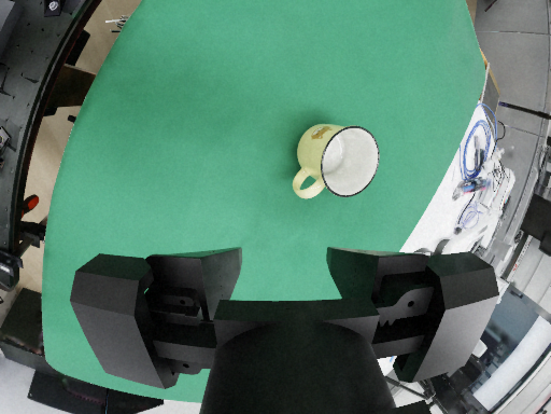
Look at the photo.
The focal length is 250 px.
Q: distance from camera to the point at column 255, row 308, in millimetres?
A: 69
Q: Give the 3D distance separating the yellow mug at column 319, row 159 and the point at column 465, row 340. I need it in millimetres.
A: 258
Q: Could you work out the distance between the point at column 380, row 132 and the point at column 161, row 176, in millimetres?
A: 368
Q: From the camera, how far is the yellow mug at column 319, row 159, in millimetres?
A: 302
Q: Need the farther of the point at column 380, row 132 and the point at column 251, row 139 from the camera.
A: point at column 380, row 132
